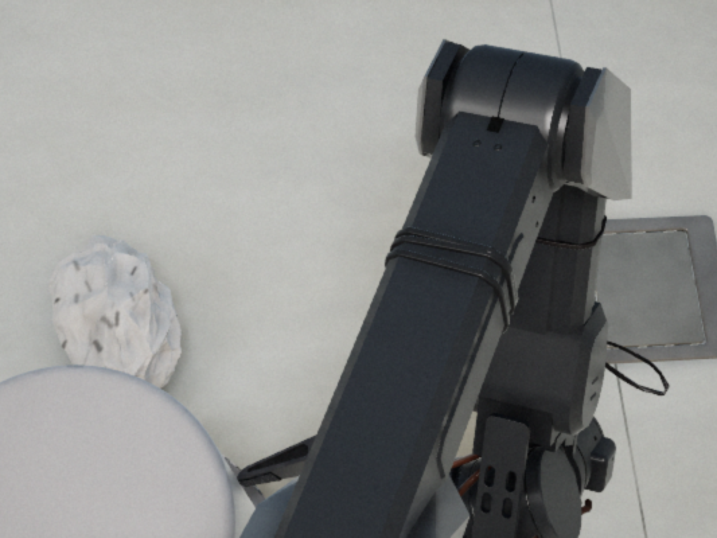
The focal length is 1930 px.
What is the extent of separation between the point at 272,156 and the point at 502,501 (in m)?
0.485

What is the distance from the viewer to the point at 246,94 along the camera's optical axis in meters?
1.480

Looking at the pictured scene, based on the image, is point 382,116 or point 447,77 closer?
point 447,77

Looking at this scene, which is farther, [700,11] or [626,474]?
[700,11]

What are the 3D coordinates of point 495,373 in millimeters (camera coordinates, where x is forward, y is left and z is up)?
(1035, -74, -56)

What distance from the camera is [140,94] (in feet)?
4.827

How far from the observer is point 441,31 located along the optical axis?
151.9cm

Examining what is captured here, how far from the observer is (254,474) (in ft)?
3.850

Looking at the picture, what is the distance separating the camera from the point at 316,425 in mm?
1372

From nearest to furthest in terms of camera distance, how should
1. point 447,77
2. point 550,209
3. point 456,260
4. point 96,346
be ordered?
1. point 456,260
2. point 447,77
3. point 550,209
4. point 96,346

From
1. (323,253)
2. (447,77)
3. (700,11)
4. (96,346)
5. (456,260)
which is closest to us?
(456,260)

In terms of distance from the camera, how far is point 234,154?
1.457 meters

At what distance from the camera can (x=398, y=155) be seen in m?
1.470

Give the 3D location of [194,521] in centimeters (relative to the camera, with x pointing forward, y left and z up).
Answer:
(105.8, 9.0, -13.8)

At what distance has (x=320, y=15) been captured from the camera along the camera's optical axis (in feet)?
4.972

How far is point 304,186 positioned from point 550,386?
46.7 centimetres

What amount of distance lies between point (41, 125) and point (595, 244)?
59.0 centimetres

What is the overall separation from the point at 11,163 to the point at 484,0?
39.6cm

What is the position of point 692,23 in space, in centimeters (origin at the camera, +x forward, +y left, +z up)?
(154.4, -26.7, 19.6)

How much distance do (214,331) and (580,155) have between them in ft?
1.820

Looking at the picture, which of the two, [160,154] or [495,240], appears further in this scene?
[160,154]

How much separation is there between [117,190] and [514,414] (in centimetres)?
49.1

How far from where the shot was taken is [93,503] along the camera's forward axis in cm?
106.2
